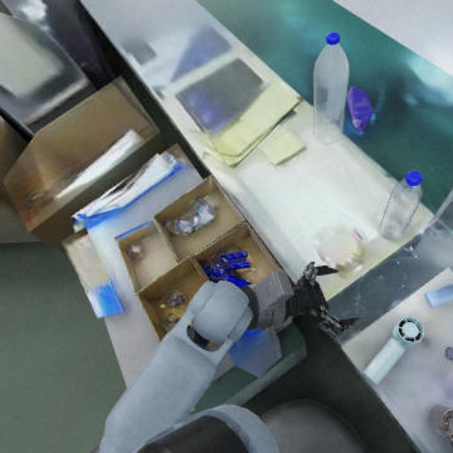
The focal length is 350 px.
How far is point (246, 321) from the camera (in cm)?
53.3
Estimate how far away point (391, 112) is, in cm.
104.5
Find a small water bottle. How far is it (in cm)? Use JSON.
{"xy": [395, 210], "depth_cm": 73.1}
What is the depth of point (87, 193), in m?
1.270
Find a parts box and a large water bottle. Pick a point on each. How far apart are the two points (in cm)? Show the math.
Parts box: pixel (189, 277), depth ≈ 92.9 cm
Large water bottle: pixel (332, 96), depth ≈ 85.5 cm
Gap in the image plane ≈ 59.0 cm
Depth gap = 92.9 - 85.5 = 7.4 cm
Straight-line distance = √(gap in the image plane² + depth gap²) = √(59.0² + 7.4²) = 59.5 cm
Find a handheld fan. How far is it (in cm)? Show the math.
Location: (380, 365)
Opposite edges: (366, 375), (418, 321)
Apparent size = √((418 - 366)² + (375 - 321)²) = 75 px
True size ≈ 15.7 cm
Distance from the camera = focal length × true size / apparent size = 350 × 15.7 / 75 = 73.3 cm
